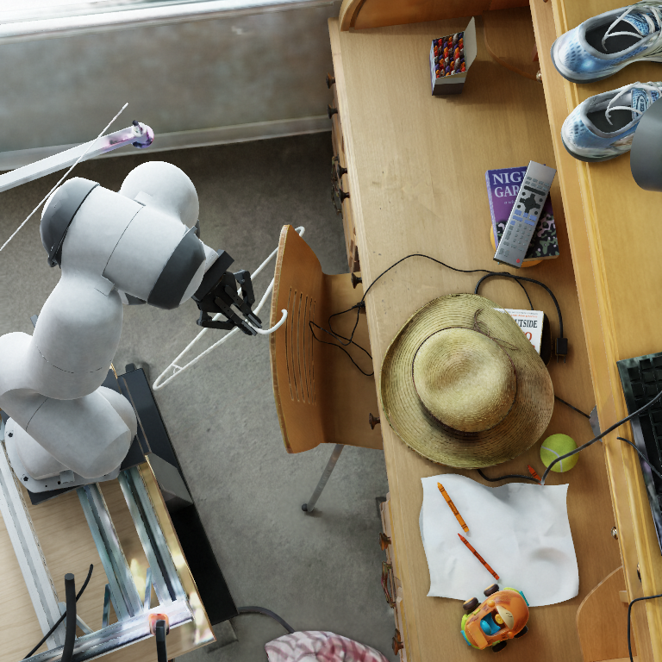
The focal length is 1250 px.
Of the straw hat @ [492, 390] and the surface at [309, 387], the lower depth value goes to the straw hat @ [492, 390].
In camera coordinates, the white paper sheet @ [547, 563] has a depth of 2.15 m.
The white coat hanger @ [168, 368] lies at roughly 2.32 m from the camera.
